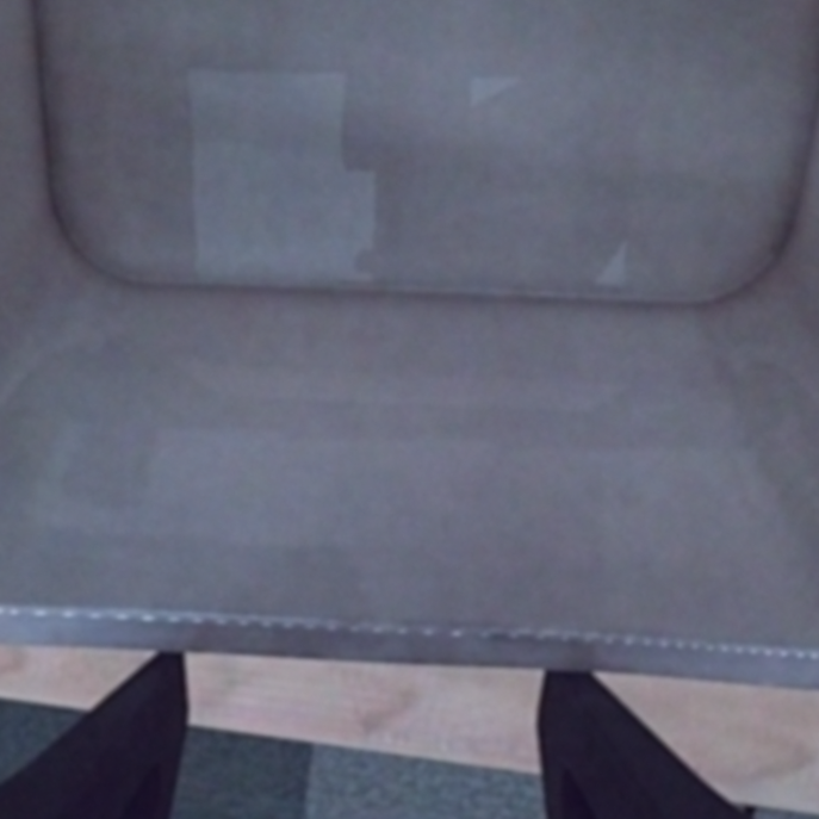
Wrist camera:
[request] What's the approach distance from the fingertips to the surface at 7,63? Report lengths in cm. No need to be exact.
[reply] 4
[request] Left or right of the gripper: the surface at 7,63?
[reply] left
